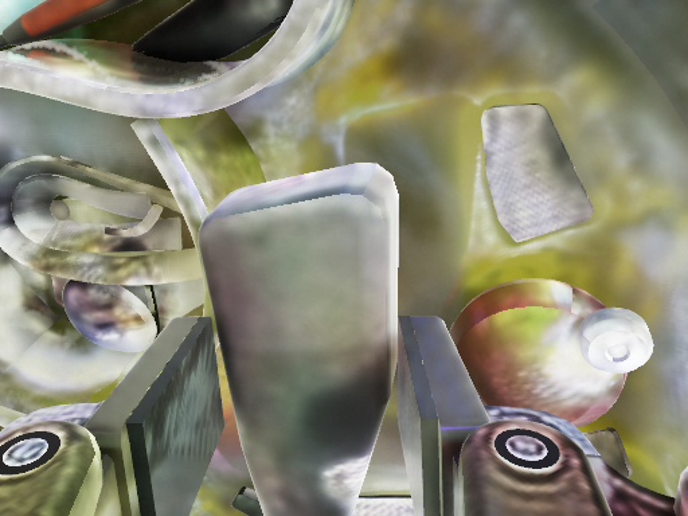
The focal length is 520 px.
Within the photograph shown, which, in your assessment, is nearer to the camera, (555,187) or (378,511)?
(555,187)

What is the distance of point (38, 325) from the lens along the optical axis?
7.09 inches

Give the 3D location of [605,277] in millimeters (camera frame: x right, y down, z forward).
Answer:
(69, 5, 138)

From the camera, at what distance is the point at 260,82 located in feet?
0.306

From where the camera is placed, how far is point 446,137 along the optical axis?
0.132 metres

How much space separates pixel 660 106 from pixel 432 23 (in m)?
0.051

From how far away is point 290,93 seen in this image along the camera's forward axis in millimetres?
134

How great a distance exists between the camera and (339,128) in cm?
13.6

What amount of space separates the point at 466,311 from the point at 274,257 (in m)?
0.077

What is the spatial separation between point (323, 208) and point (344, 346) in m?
0.024

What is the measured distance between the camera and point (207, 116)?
0.435 feet

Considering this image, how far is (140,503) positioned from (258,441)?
0.127 ft

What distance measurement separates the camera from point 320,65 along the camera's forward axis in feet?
0.425

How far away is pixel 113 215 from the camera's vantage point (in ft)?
0.519

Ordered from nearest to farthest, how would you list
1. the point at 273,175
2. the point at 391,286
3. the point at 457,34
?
the point at 391,286 < the point at 457,34 < the point at 273,175

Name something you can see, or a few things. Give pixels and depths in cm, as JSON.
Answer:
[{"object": "small grey tapered block", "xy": [524, 141], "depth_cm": 12.5}]

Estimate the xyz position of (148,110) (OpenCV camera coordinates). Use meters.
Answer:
(-0.037, -0.028, 0.099)

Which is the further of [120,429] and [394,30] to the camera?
[394,30]
